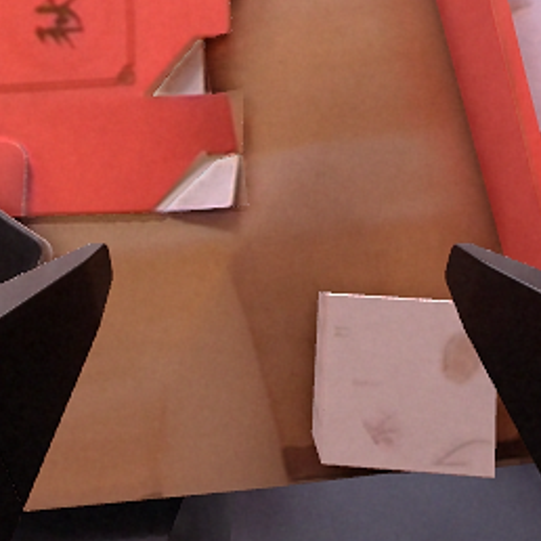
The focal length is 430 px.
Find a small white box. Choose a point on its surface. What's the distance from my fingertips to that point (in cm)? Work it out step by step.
Where the fingertips would meet: at (278, 262), depth ~ 11.0 cm
Small white box: at (422, 353), depth ~ 21.0 cm
Ahead = object depth - fingertip depth = 21.0 - 11.0 = 10.0 cm
Right of the fingertips ~ 7.8 cm
Down from the fingertips ~ 4.8 cm
Distance = sqrt(ahead**2 + right**2 + down**2) = sqrt(10.0**2 + 7.8**2 + 4.8**2) = 13.6 cm
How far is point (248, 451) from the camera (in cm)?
25.2
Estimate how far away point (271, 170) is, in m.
0.265
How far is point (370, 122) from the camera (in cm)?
26.5
